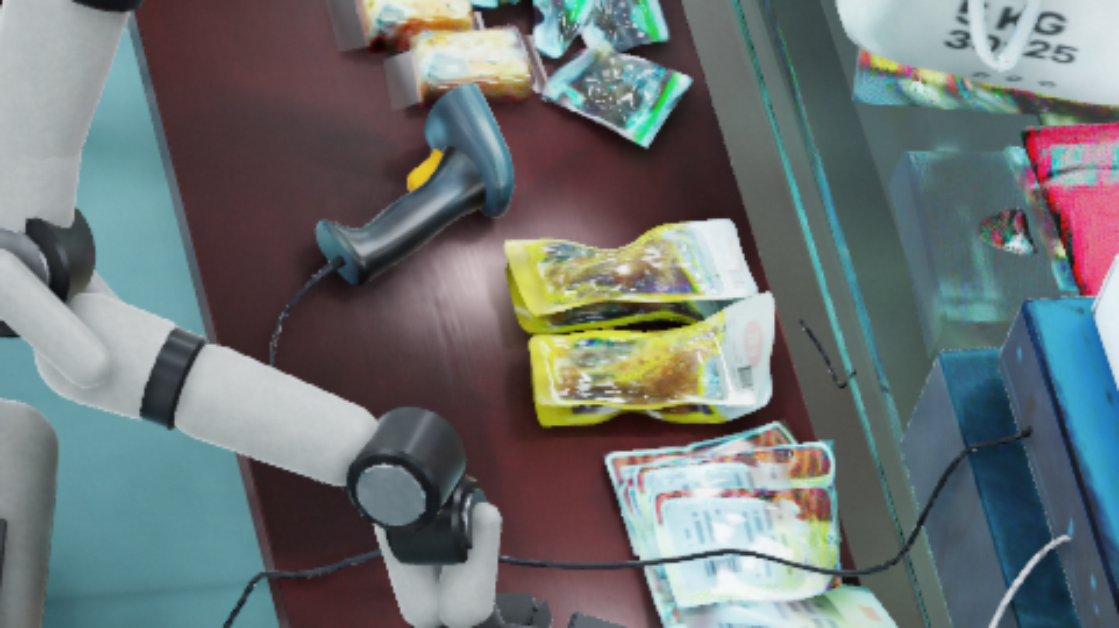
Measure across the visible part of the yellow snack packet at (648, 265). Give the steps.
True size ≈ 16.9 cm
Endpoints: (514, 278), (743, 257)
Size in pixels = sqrt((743 - 514)^2 + (278 - 257)^2) = 230 px
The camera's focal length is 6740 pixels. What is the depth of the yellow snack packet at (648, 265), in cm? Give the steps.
Distance from the camera = focal length * true size / size in pixels = 6740 * 16.9 / 230 = 495.2 cm
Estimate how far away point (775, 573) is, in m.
4.668
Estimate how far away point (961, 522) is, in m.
4.546
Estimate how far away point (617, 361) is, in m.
4.726
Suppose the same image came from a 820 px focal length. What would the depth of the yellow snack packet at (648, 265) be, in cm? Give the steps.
Distance from the camera = focal length * true size / size in pixels = 820 * 16.9 / 230 = 60.3 cm
